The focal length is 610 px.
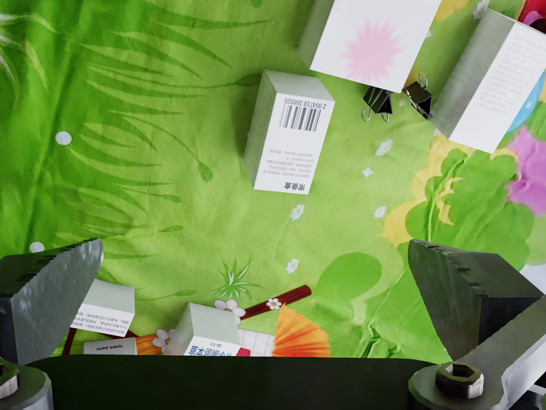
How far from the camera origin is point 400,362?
87mm

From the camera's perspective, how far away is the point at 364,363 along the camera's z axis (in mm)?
87

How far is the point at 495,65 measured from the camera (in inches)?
15.07

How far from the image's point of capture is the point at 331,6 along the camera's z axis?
34.3 centimetres

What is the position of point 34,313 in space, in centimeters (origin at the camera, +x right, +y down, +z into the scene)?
(-4.9, 2.2, 12.5)

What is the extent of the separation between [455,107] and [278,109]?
127 mm

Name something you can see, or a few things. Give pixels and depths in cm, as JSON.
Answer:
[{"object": "black binder clip", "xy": [375, 103], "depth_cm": 39.8}, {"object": "white box", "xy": [477, 84], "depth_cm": 39.0}]

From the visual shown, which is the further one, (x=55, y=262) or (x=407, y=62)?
(x=407, y=62)

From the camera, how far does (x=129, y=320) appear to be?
433 millimetres

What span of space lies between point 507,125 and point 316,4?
15.4 cm

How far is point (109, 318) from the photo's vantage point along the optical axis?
1.407ft

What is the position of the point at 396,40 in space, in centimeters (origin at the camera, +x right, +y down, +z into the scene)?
(7.3, -9.7, 36.1)

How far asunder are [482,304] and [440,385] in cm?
5.1

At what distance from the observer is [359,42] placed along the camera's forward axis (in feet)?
1.17

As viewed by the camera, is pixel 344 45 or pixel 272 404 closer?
pixel 272 404

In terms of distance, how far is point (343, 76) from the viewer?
36.6 cm

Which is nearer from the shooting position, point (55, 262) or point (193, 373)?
point (193, 373)

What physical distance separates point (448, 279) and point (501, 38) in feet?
0.95
